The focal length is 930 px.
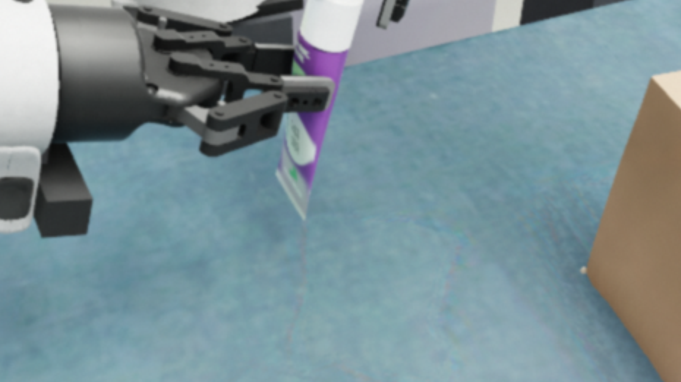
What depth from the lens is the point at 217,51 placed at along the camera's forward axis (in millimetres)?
562

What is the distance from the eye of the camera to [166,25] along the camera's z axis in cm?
57.6

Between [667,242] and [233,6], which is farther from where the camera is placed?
[233,6]

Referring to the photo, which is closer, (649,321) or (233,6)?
(649,321)

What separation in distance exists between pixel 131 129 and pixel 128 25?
0.183 feet

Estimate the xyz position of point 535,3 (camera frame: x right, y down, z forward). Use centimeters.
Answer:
(24.6, -23.7, 117.5)

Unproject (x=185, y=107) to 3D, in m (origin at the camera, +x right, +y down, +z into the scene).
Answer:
(-0.084, -0.045, 0.505)

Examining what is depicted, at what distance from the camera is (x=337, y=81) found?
22.81 inches

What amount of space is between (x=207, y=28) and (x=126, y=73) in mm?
105

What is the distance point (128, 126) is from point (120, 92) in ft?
0.075

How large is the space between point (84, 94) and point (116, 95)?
17mm

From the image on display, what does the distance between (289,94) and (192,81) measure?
6.1 centimetres

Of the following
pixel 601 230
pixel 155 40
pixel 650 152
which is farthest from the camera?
pixel 601 230

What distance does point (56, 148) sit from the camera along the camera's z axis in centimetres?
53.9

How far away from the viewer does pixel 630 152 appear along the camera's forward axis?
58.9 centimetres

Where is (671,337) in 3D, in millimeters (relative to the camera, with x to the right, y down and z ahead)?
(203, 90, 569)

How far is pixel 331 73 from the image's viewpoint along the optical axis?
572mm

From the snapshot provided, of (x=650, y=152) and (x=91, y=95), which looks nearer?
(x=91, y=95)

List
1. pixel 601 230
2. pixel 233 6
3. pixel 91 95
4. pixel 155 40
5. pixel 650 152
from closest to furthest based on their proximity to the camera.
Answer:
pixel 91 95 → pixel 155 40 → pixel 650 152 → pixel 601 230 → pixel 233 6

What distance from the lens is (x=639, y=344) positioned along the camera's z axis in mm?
605

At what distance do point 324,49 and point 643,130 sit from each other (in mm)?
203

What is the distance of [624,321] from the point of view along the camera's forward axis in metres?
0.617

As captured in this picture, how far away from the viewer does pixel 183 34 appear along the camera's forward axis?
550 mm
